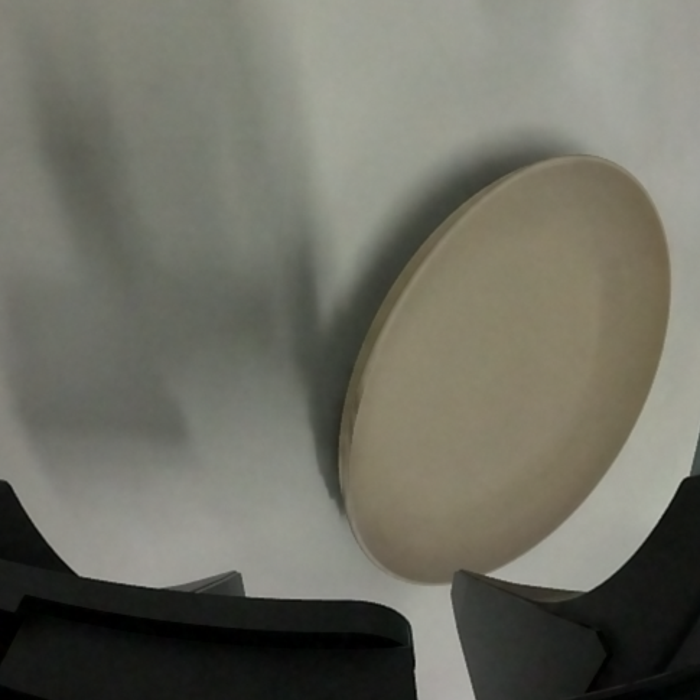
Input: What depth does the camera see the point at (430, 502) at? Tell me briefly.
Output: Roughly 27.0 cm from the viewpoint.
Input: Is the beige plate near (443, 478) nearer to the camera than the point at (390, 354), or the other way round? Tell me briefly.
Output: The point at (390, 354), by the look of it.
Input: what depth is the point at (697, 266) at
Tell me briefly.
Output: Roughly 35.7 cm.
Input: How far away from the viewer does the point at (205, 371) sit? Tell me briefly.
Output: Around 18.6 cm.
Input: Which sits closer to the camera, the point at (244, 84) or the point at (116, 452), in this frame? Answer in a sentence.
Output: The point at (244, 84) is nearer.
